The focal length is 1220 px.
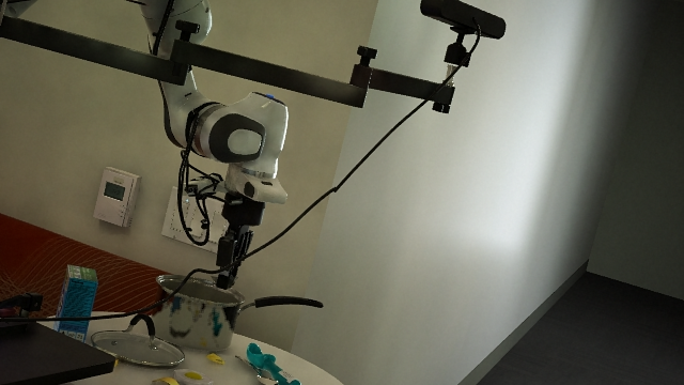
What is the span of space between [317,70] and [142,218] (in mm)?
520

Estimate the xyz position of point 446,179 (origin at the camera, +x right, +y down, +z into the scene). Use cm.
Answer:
(30.7, -3.9, 361.4)

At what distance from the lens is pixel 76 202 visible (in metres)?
2.746

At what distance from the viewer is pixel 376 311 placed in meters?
3.237

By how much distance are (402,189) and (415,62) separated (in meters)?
0.379

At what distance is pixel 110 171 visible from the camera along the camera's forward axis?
8.808 ft

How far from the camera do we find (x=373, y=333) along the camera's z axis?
10.730 feet

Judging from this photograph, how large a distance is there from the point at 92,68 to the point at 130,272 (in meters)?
0.484

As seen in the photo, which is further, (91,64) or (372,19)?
(91,64)

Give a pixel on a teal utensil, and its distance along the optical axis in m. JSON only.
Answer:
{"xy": [282, 379], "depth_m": 2.175}

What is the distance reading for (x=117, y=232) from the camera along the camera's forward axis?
271.4 centimetres

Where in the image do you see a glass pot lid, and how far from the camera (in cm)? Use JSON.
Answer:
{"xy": [165, 351], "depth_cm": 215.3}

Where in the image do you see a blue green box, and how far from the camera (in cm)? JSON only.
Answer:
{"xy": [79, 303], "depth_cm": 211.6}

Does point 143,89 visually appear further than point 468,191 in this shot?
No

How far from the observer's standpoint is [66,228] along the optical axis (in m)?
2.758

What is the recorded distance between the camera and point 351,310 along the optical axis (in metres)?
2.976

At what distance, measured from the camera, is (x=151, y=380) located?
2.050 metres

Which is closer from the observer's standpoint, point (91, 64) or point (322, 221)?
point (322, 221)

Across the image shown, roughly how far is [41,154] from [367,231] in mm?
775

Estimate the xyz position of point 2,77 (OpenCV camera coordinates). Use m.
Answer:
(-0.776, -0.263, 2.799)
